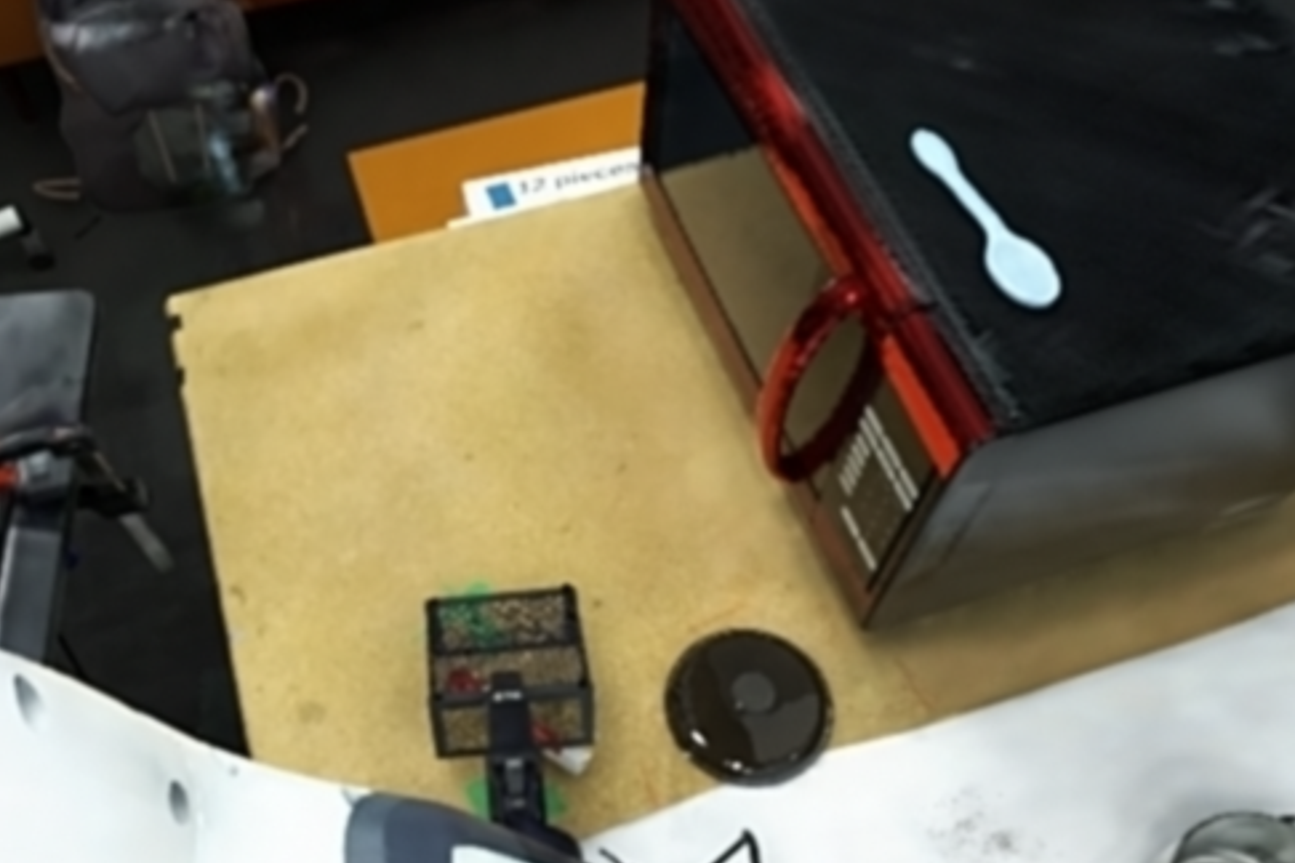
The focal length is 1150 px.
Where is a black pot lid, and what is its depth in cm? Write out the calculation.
Location: (779, 709)
Edge pixels: (663, 708), (833, 708)
Apparent size = 833 − 663 = 170 px
True size ≈ 12.3 cm
Depth = focal length × true size / apparent size = 1150 × 12.3 / 170 = 83.2 cm
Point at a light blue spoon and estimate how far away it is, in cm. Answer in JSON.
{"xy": [1029, 286], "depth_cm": 66.8}
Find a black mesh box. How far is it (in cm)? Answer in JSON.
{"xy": [536, 595], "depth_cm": 83.0}
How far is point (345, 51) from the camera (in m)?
2.274
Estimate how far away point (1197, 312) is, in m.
0.658
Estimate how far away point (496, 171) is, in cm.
210.6
